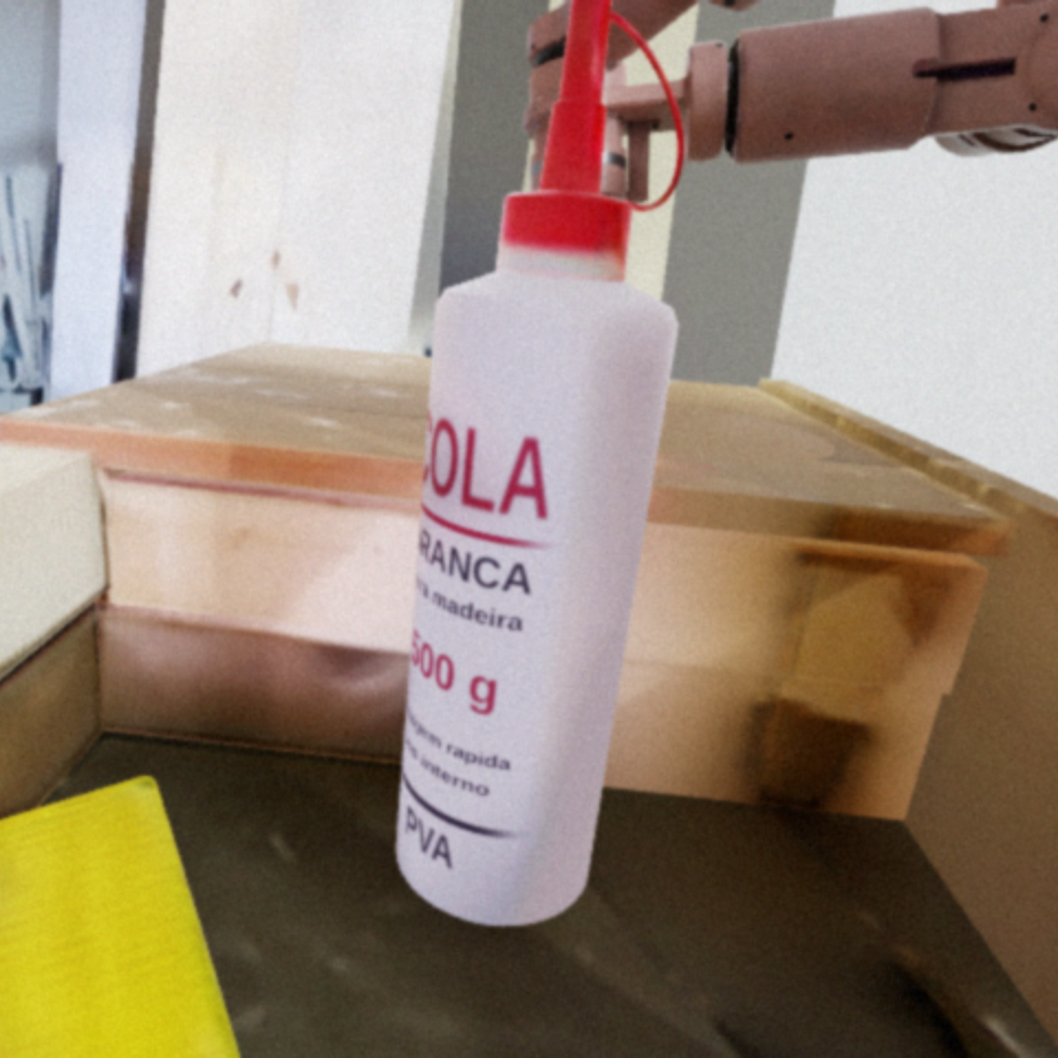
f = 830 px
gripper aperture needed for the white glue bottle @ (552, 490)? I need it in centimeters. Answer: 5.7
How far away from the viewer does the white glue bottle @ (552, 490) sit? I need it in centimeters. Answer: 19.4
